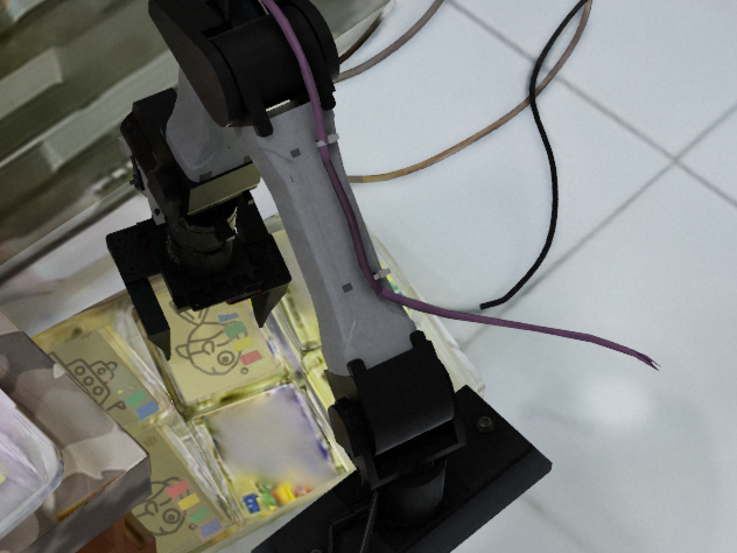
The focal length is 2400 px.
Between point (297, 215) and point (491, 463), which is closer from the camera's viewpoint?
point (297, 215)

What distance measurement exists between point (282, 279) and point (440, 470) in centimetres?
37.7

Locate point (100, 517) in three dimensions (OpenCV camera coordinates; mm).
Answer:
(-209, 188, 1879)

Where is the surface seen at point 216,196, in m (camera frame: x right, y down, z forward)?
(-0.123, -0.064, 1.936)

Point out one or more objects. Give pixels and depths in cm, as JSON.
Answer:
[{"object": "brown cable", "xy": [496, 126], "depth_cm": 238.7}, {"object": "brownish-grey cable", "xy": [423, 21], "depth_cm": 246.2}, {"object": "thin black cable", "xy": [560, 28], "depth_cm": 245.4}]

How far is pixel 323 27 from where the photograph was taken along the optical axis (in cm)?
169.7

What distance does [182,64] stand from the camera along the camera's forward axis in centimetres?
173.5

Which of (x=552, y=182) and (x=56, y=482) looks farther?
(x=552, y=182)

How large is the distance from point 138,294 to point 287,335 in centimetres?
17.7

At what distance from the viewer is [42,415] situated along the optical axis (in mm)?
1885

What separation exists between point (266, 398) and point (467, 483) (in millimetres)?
361

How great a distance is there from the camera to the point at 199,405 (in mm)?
2148

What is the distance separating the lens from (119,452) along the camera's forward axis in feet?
6.126

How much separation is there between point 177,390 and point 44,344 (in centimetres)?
12.7

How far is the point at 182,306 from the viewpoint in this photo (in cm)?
207.3

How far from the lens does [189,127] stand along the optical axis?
1.867 m

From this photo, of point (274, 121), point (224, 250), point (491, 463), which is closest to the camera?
point (274, 121)

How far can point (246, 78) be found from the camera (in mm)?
1678
